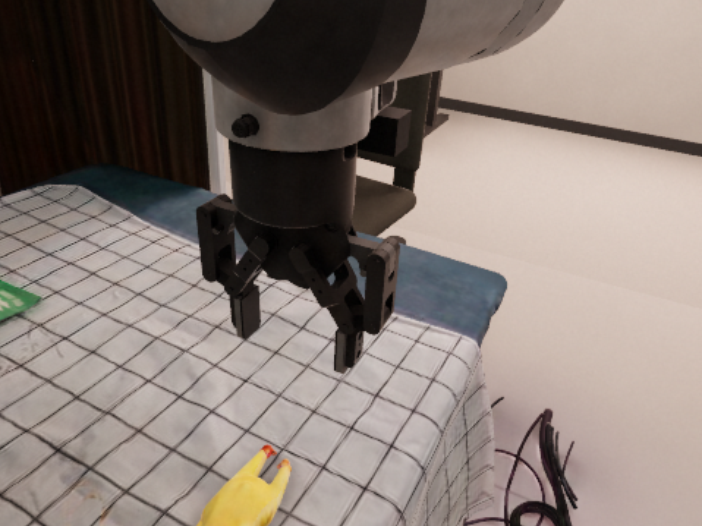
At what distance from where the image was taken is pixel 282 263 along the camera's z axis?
35.6 cm

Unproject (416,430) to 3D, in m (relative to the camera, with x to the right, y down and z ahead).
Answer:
(0.059, 0.149, 0.483)

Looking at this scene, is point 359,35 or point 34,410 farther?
point 34,410

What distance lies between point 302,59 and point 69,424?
441 mm

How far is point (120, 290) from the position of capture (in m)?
0.641

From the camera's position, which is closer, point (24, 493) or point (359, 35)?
point (359, 35)

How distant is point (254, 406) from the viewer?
1.633 feet

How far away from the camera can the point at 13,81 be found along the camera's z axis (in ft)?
3.355

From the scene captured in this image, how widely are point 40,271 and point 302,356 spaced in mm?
350

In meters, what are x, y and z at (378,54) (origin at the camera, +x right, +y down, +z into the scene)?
(0.008, -0.056, 0.147)

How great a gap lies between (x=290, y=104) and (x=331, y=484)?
34.6cm

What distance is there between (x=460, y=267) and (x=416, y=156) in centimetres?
75.6

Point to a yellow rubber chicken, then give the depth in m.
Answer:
[224, 516], 0.375 m

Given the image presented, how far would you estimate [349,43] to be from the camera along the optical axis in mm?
139

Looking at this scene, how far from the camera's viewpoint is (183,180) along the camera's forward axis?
1355mm

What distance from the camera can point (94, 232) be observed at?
2.463ft

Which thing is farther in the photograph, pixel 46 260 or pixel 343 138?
pixel 46 260

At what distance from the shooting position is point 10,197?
2.644 ft

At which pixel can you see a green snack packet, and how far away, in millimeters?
(3, 298), 595 millimeters
